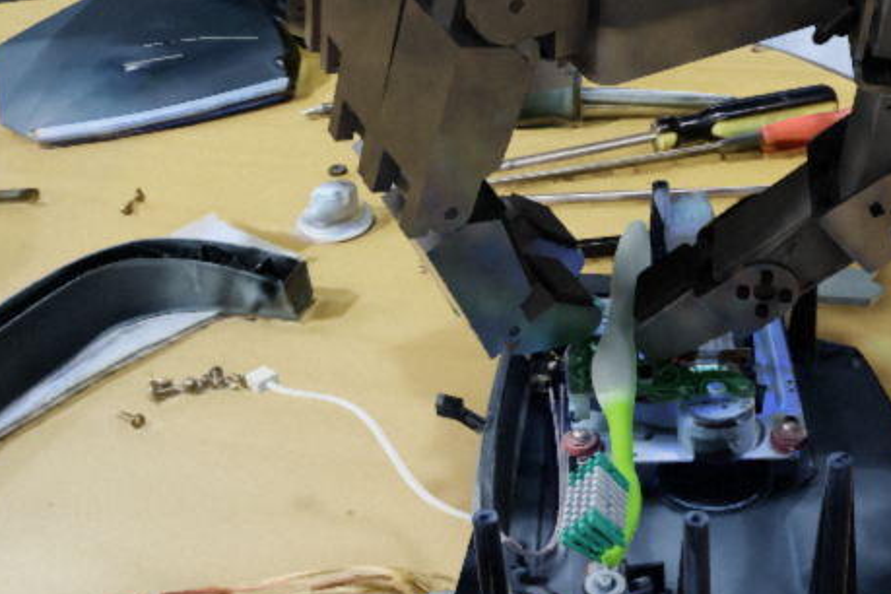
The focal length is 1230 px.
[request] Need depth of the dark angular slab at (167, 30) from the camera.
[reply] 70.6cm
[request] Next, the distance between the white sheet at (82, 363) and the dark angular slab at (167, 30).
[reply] 30.9cm
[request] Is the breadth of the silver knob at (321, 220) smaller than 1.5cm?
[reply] no
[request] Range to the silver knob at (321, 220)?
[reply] 53.3cm
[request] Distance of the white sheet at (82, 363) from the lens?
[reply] 45.8cm
